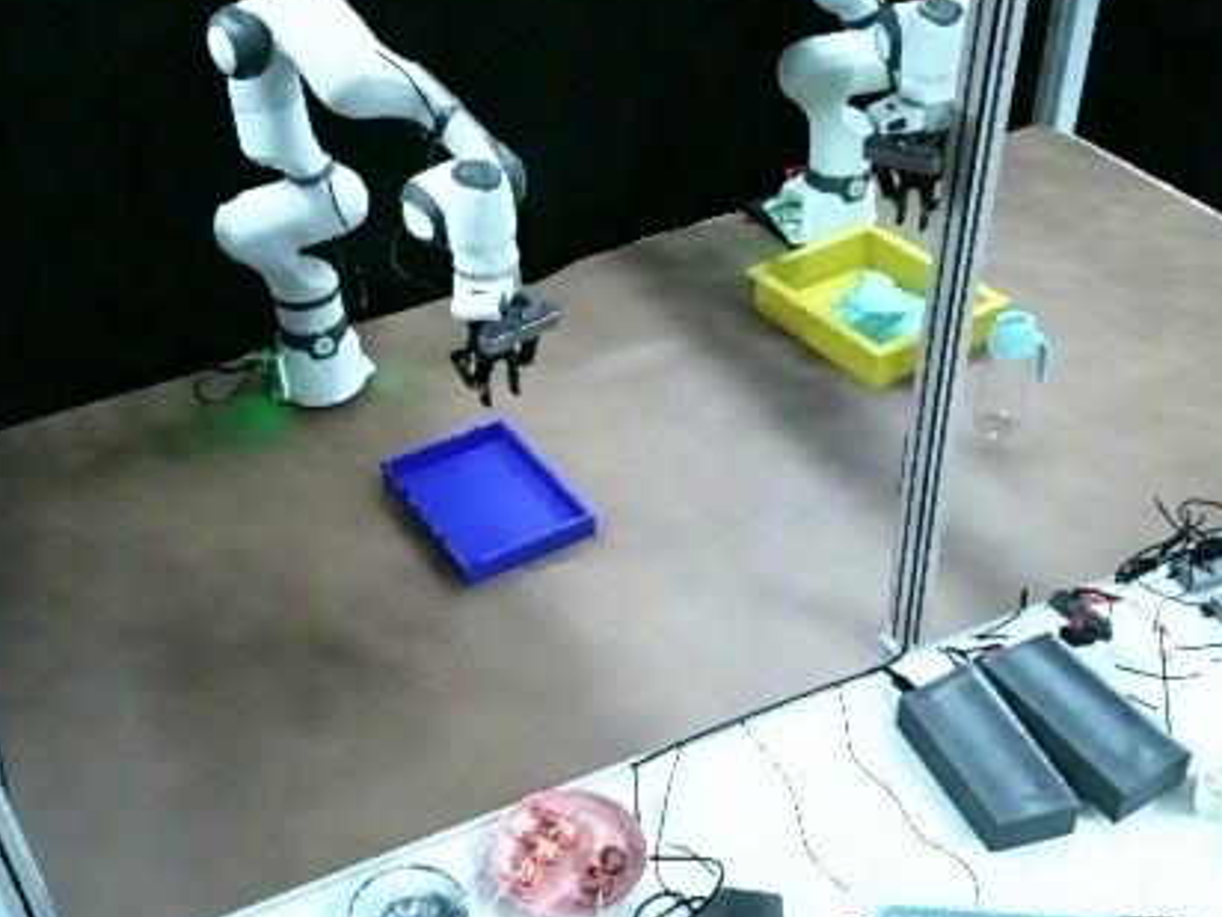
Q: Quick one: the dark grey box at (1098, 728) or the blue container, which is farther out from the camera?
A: the blue container
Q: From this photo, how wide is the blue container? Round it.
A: 0.2 meters
